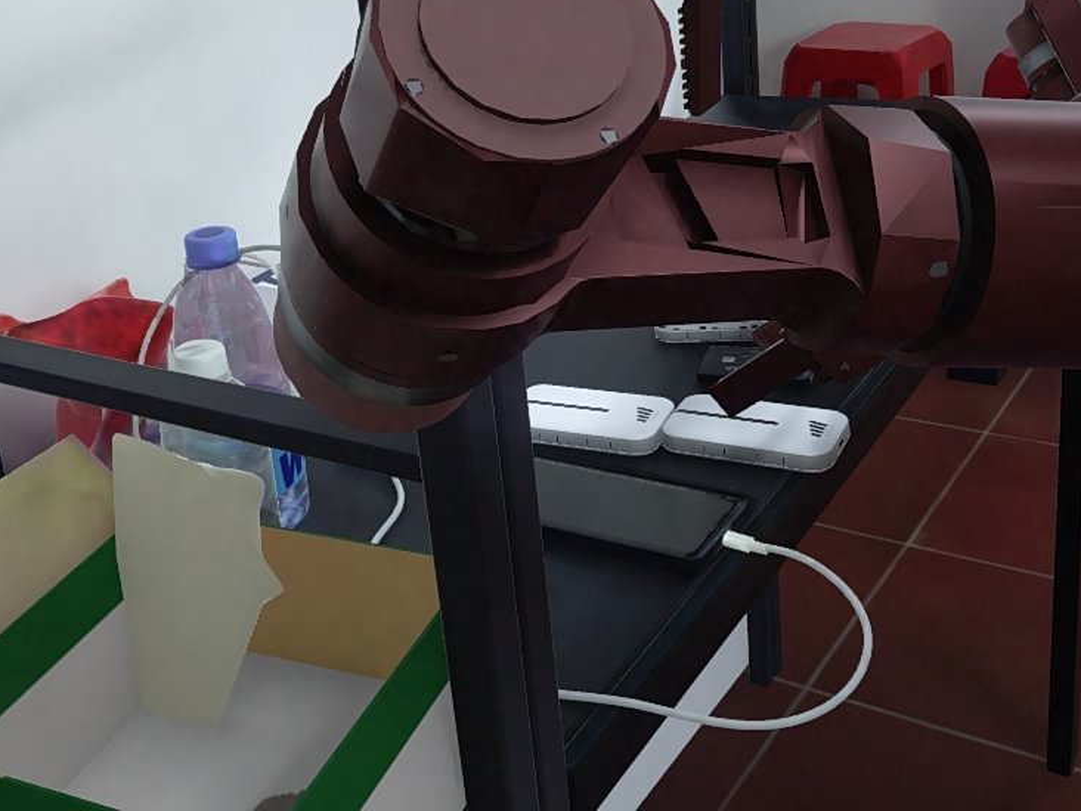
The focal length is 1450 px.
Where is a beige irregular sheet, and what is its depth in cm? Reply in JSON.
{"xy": [200, 539], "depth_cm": 70.3}
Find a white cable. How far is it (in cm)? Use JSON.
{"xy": [802, 718], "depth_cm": 70.3}
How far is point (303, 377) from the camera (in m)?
0.412
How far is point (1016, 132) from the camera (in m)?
0.369
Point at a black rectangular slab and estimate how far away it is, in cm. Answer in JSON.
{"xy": [612, 511], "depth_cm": 85.4}
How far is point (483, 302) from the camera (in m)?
0.335
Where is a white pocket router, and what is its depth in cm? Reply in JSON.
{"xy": [807, 440], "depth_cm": 88.5}
